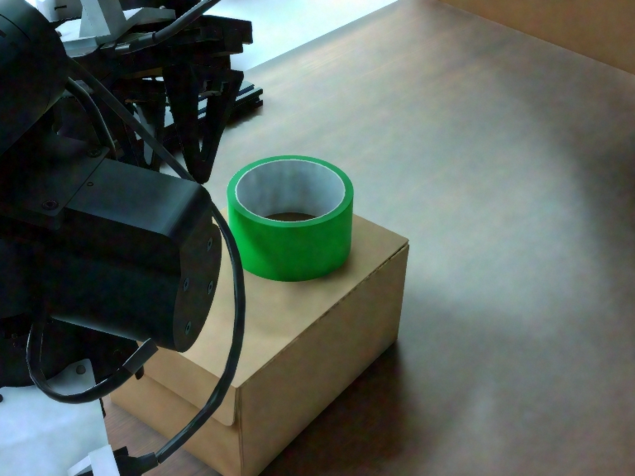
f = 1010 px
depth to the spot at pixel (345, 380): 30 inches
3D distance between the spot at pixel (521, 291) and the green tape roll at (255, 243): 11 inches
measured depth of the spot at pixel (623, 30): 46 inches
